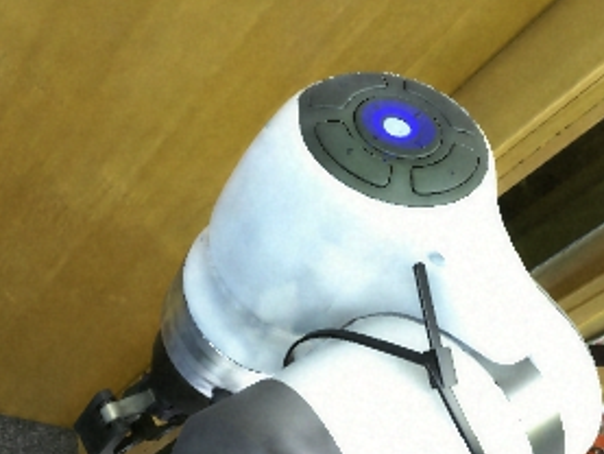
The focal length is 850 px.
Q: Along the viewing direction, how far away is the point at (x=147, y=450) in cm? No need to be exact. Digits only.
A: 165
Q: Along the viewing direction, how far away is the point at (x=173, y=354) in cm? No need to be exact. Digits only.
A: 42
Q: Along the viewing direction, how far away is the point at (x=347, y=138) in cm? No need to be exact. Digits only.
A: 30
